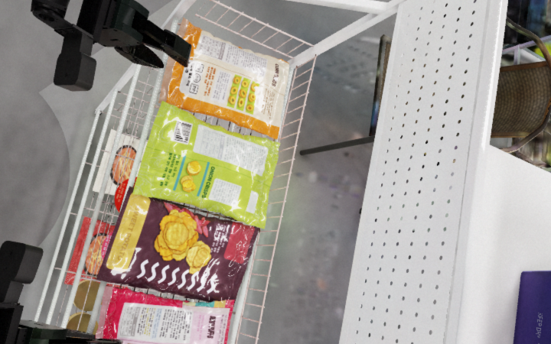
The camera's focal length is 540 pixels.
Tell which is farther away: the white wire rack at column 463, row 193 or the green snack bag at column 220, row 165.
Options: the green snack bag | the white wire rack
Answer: the green snack bag
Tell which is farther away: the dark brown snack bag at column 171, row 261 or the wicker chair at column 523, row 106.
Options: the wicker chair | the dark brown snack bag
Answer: the wicker chair
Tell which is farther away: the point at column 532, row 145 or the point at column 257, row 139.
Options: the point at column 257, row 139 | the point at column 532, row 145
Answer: the point at column 532, row 145
